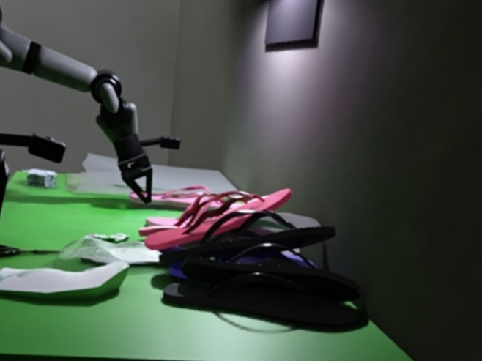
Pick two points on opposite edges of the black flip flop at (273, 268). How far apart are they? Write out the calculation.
Physical span ≈ 20.6 cm
Edges: (193, 257), (350, 279)
Span in the image = √((350 - 193)² + (279 - 257)²) = 159 px
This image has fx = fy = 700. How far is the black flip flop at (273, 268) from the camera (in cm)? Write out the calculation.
Depth = focal length · physical span / span in the image = 700 · 20.6 / 159 = 90.7 cm
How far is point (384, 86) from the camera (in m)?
0.90
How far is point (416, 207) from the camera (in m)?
0.80
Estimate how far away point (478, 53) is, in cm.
68.0
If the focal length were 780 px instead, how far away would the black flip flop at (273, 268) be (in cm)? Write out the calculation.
Depth = focal length · physical span / span in the image = 780 · 20.6 / 159 = 101.1 cm
